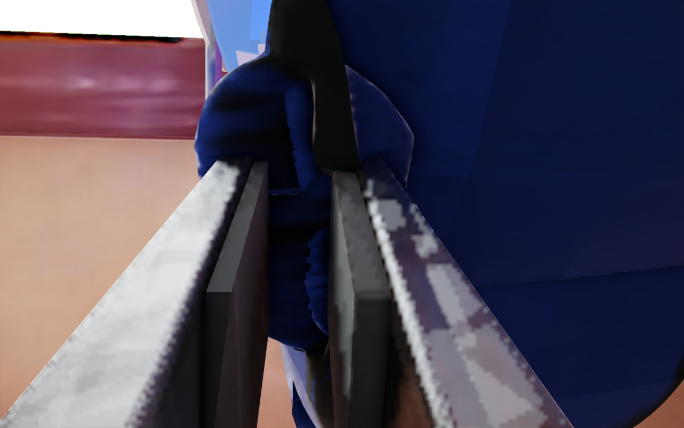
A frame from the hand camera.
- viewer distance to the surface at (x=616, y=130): 9.5 centimeters
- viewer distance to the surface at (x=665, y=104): 9.5 centimeters
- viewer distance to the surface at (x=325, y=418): 9.5 centimeters
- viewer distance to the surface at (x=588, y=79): 8.8 centimeters
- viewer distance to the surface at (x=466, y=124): 8.7 centimeters
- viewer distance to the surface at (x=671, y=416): 38.7 centimeters
